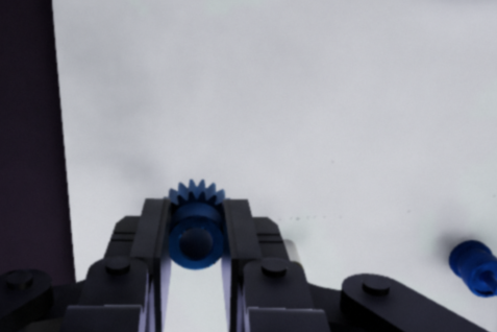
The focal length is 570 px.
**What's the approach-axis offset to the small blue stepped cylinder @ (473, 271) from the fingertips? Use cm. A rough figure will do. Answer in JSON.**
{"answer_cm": 3}

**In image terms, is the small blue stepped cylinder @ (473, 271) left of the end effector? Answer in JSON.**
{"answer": false}

